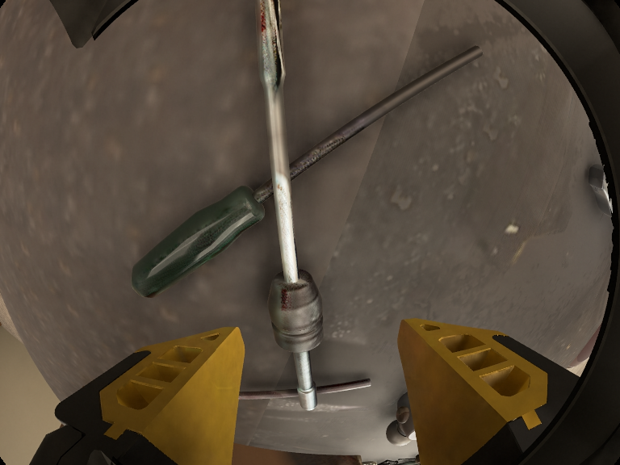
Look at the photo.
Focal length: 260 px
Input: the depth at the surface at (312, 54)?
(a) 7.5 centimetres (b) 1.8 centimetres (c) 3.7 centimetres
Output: (a) 7.5 centimetres
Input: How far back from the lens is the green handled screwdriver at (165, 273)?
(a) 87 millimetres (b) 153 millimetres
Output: (a) 87 millimetres
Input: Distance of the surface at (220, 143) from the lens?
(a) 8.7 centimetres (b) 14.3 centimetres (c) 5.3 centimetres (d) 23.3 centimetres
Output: (a) 8.7 centimetres
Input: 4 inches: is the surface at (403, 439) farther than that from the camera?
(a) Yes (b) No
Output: (a) Yes
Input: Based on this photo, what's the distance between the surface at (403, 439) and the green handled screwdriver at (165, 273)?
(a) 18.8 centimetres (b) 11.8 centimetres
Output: (a) 18.8 centimetres
